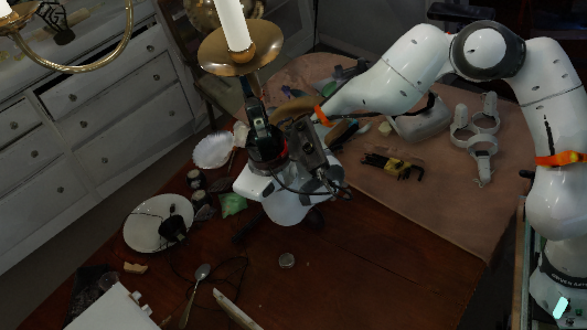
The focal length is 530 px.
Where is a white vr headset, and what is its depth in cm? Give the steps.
Location: (431, 126)
Edges: (397, 133), (444, 104)
Size in the image = sqrt((444 - 397)^2 + (133 - 104)^2) = 55 px
True size ≈ 18.0 cm
Distance = focal length * true size / size in the image = 530 * 18.0 / 55 = 173.5 cm
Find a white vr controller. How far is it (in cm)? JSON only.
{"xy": [491, 107], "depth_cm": 168.1}
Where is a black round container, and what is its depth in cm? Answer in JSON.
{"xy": [173, 225], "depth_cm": 158.9}
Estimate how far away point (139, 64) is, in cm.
260.6
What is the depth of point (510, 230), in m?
1.484
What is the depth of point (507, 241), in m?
1.490
